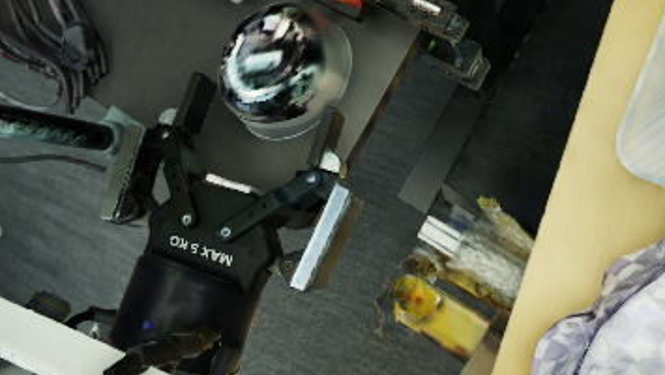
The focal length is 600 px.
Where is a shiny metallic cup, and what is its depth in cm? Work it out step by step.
Location: (311, 64)
Edges: (237, 116), (331, 21)
Apparent size = sqrt((331 - 237)^2 + (116 - 21)^2) = 134 px
Real size: about 8.3 cm
Depth = focal length * real size / apparent size = 600 * 8.3 / 134 = 37.2 cm
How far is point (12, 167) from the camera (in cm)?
150.5
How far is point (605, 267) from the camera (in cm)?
43.1
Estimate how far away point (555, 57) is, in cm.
118.4
